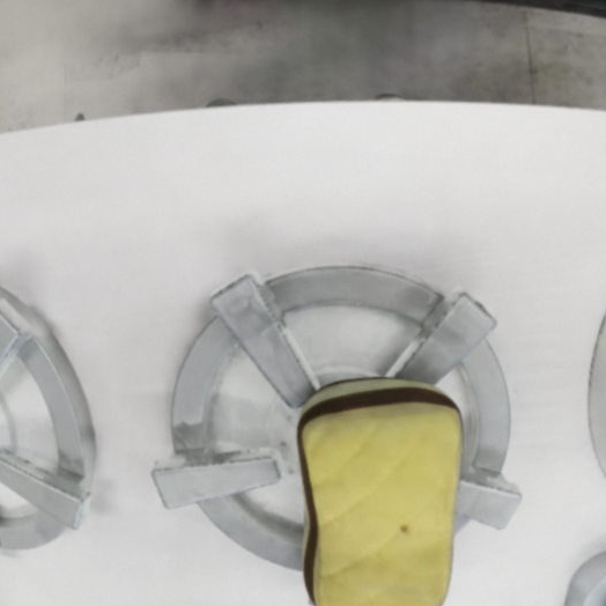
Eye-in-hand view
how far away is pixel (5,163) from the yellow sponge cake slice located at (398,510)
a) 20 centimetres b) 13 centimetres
a
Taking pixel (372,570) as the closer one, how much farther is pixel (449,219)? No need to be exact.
5 centimetres
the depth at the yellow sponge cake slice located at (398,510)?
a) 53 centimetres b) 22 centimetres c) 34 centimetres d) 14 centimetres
d
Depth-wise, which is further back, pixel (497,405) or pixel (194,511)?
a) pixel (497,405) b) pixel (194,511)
b
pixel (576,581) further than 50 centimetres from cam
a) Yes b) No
b
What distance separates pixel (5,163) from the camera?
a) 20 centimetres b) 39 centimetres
a
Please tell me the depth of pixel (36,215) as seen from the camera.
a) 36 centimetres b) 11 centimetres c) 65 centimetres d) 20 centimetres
d
